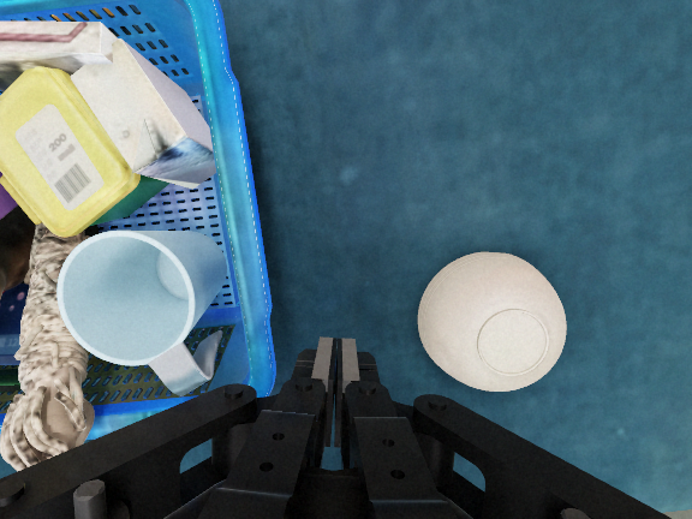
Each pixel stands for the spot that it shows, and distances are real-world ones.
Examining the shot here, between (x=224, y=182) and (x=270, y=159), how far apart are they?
0.351 feet

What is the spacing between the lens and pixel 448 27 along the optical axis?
0.305 metres

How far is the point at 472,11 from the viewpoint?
0.303m

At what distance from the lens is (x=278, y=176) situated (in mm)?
323

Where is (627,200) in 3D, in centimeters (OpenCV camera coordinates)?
(22.4, -4.7, 32.7)

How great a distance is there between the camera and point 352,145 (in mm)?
319

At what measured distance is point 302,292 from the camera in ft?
1.114

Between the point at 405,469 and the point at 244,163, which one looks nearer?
the point at 405,469

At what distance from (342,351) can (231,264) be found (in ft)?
0.709

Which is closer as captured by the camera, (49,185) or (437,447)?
(437,447)

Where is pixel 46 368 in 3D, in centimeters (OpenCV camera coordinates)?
(-17.7, 6.4, 23.2)

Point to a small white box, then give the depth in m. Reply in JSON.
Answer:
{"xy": [167, 143], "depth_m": 0.233}

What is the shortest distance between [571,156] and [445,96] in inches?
4.34

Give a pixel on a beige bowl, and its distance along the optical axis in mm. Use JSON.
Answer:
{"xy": [517, 334], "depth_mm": 288}

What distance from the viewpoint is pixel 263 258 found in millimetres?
232

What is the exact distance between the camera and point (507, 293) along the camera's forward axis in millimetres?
288

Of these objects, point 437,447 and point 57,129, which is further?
point 57,129

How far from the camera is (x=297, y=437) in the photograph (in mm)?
81

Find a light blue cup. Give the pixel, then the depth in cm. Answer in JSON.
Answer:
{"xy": [167, 272], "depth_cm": 32.9}

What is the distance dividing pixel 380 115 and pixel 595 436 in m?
0.334
